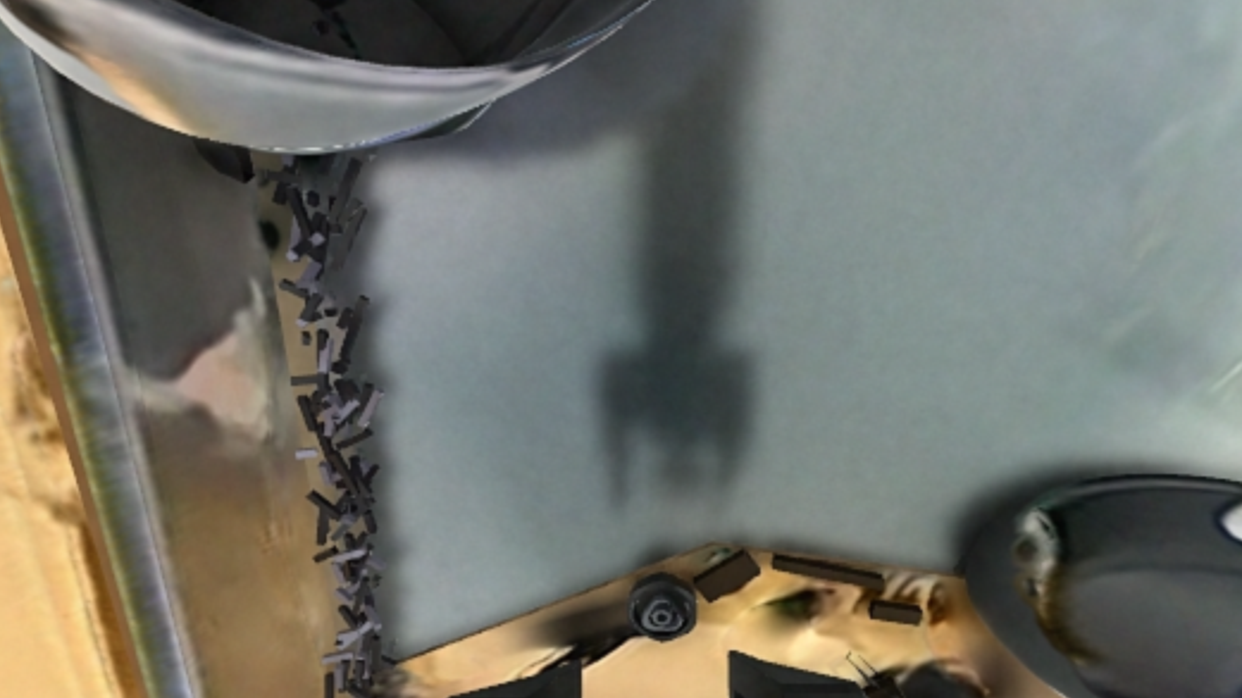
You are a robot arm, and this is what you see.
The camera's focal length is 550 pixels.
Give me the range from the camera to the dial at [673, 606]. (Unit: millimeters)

Measured from the camera, the dial at [673, 606] is 226 millimeters away.

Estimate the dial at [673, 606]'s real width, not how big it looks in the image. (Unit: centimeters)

The real width of the dial at [673, 606] is roughly 3 centimeters.

